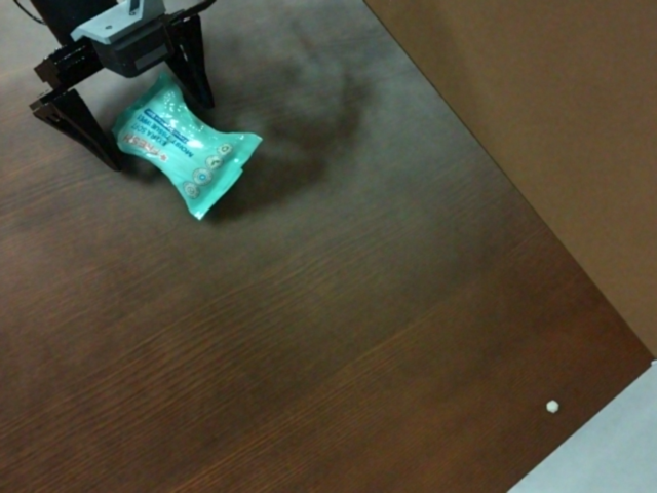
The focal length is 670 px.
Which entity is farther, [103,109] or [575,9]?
[103,109]

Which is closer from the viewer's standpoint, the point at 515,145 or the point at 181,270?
the point at 181,270

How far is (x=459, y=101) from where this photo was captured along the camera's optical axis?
647 millimetres

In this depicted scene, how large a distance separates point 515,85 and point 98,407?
42.3 centimetres

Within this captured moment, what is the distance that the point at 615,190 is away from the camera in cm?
53.7

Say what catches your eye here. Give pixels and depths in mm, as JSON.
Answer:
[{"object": "light turquoise wrapped packet", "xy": [141, 134], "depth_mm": 541}]

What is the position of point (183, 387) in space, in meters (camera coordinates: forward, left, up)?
(0.508, 0.110, -0.107)

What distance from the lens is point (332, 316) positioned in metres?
0.554

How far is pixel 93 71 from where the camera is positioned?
55.2 centimetres

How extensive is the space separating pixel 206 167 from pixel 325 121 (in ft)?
0.458

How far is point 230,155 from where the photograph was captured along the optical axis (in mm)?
544

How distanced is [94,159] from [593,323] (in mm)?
459

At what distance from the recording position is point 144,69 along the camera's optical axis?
471 mm

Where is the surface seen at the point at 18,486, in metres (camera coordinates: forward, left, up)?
(0.461, 0.213, -0.165)

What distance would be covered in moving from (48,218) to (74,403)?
0.151m

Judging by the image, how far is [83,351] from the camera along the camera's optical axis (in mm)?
504

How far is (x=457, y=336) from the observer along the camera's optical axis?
1.870 feet

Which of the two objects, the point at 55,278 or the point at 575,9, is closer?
the point at 575,9
